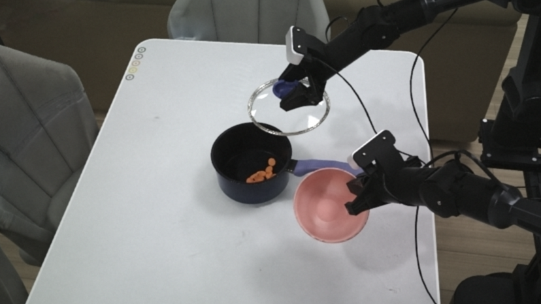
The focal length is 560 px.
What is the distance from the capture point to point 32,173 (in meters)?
1.50

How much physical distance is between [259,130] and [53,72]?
58.9cm

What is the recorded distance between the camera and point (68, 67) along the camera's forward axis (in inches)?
56.87

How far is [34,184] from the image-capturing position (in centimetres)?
149.9

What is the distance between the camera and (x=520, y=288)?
1.56 meters

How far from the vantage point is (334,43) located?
1.02 metres

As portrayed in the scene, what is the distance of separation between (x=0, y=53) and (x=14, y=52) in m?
0.03

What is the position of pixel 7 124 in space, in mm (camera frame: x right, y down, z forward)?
(-665, -70, 1420)

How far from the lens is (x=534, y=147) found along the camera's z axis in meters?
1.21

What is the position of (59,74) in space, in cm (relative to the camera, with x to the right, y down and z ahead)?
(-53.6, -19.8, 142.9)

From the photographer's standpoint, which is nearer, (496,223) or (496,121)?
(496,223)

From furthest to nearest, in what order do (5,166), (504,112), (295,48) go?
(5,166) → (504,112) → (295,48)

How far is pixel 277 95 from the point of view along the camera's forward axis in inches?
43.11

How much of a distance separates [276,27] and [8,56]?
727mm

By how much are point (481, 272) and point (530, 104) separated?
3.085 feet

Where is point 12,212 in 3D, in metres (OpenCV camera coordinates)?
(-0.628, 0.149, 1.366)

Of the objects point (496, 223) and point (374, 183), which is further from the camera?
point (374, 183)

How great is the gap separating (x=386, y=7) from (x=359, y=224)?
377 millimetres

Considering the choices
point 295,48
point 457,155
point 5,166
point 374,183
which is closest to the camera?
point 457,155

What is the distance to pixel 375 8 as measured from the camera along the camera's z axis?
0.98 meters

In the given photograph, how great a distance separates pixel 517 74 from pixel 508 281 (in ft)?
2.56

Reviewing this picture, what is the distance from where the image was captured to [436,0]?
0.95 metres

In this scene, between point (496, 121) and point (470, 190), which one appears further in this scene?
point (496, 121)
